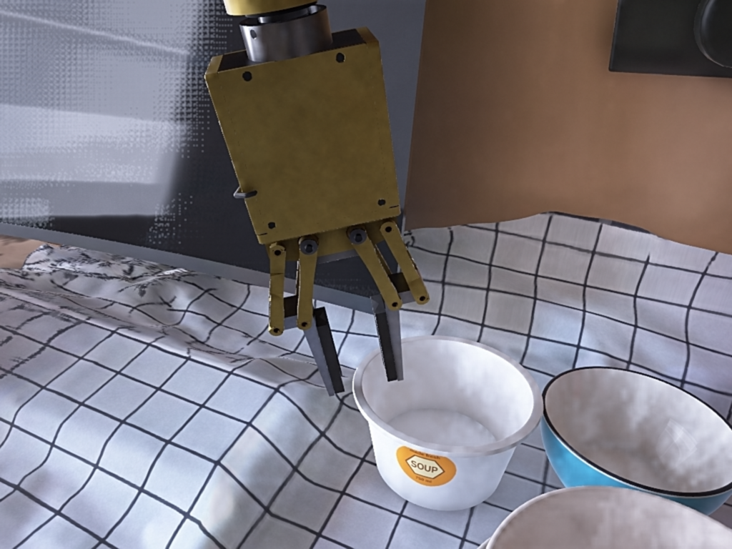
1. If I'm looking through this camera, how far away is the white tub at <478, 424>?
46.1 centimetres.
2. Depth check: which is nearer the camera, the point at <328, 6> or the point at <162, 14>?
The point at <328, 6>.
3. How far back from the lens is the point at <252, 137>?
25.4 centimetres.
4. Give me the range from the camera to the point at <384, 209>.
28.8 centimetres.
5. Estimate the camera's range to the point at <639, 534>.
30.5 centimetres.
